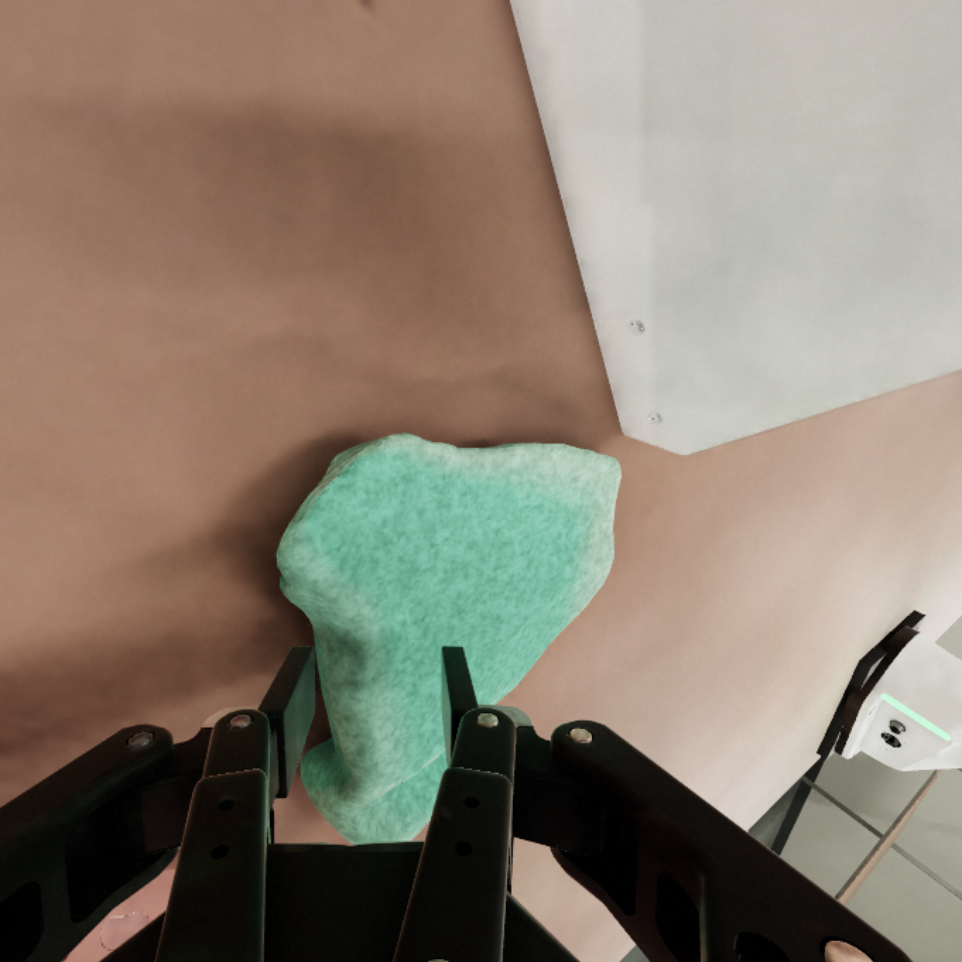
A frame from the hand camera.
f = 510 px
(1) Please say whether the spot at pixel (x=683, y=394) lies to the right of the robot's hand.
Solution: yes
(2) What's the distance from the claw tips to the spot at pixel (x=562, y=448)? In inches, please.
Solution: 4.0
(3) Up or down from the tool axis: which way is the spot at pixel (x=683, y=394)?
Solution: up
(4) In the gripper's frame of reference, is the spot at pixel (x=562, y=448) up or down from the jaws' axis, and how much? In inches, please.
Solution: 2.7 up
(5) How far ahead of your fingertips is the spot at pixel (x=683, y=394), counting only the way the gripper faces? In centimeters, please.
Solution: 3.9
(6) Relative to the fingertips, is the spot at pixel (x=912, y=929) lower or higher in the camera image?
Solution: lower
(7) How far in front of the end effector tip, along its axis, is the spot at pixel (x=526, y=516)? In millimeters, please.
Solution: 38
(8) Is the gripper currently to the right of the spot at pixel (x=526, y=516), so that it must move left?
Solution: no
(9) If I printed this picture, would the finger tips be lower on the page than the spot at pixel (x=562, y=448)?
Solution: yes
